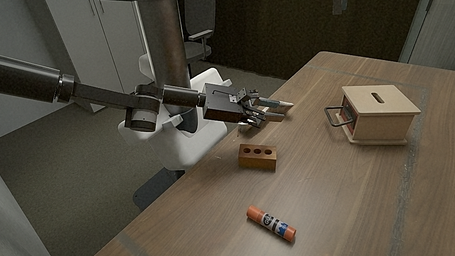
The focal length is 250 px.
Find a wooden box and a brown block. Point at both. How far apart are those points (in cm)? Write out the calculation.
Wooden box: at (399, 115), depth ≈ 65.6 cm
Brown block: at (248, 155), depth ≈ 66.6 cm
Offset across the image ≈ 41.4 cm
Depth offset = 66.6 − 65.6 = 1.0 cm
Straight-line distance = √(offset across the image² + depth offset²) = √(41.4² + 1.0²) = 41.4 cm
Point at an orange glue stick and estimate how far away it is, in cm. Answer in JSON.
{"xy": [290, 230], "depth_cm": 49.9}
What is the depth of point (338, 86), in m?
0.99
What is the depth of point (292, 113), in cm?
87.4
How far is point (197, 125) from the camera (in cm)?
106.6
